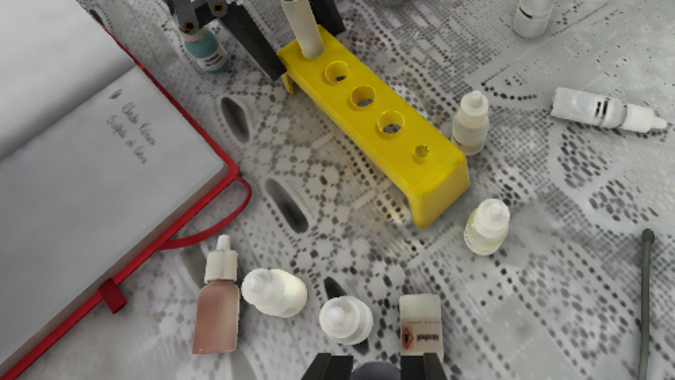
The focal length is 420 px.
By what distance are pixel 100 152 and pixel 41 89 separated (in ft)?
0.240

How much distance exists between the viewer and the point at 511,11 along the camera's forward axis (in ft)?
1.053

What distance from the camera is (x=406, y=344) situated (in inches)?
9.65

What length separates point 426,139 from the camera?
24.7cm

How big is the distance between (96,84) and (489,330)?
0.343m

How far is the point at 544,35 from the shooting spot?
12.10 inches

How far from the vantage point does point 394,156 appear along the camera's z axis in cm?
24.9

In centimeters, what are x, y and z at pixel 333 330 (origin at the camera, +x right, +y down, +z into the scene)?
(0.3, 6.3, 22.1)

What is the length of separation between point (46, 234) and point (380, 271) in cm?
22.4

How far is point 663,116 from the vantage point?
268mm

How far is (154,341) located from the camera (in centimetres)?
29.9

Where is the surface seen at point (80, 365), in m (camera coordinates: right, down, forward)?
(-0.146, 0.098, 0.304)

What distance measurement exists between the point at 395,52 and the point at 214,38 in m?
0.144

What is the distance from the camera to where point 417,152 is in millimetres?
255
